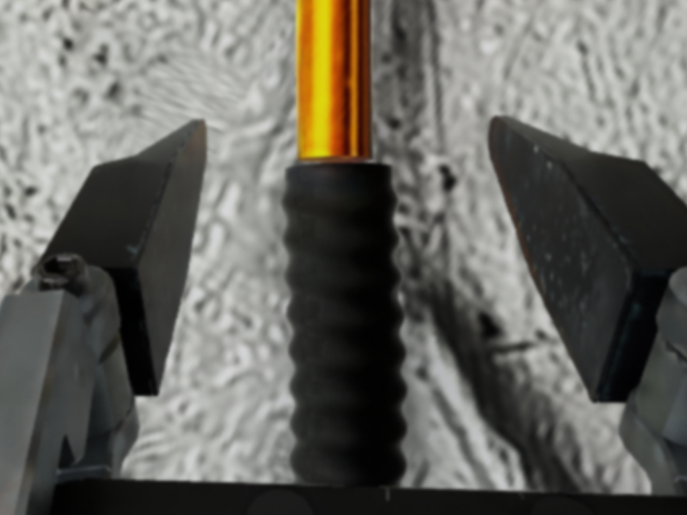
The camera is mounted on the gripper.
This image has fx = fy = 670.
**Question:** How far from the tips of my gripper is pixel x=616, y=114 in cm?
**Answer:** 9.1 centimetres

**Question:** Tell me whether the jaws would still fall short of pixel x=5, y=281 once pushed 5 centimetres along their axis. (Y/N)
**Answer:** N

**Question:** Lining up with pixel x=5, y=281 — what's the left/right and up/down move for the gripper in cm?
**Answer:** 8.9 centimetres left; 5.9 centimetres down

